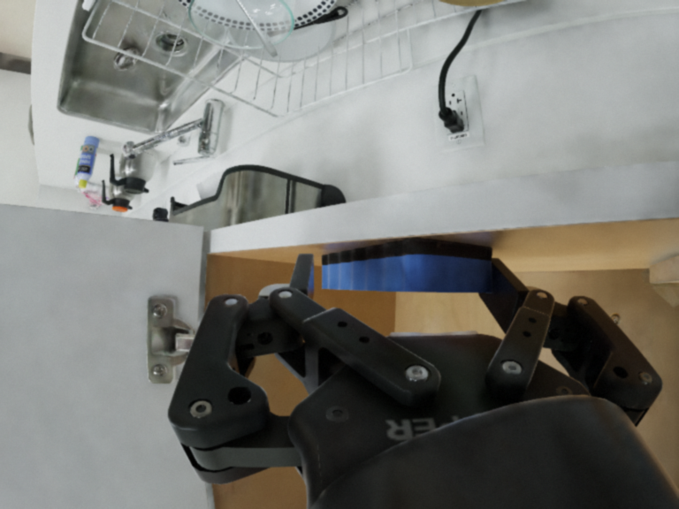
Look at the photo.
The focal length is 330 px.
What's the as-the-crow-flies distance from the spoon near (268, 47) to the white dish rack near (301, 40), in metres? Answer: 0.209 metres
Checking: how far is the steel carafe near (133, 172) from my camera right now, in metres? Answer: 1.126 metres
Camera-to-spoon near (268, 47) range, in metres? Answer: 0.430 metres
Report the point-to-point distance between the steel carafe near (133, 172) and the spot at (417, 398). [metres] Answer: 1.393 metres
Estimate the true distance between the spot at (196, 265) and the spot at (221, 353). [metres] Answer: 0.175 metres
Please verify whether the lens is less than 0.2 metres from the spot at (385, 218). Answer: yes
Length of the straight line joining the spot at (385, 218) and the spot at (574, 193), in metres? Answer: 0.077 metres
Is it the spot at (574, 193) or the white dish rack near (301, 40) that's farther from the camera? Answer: the white dish rack near (301, 40)
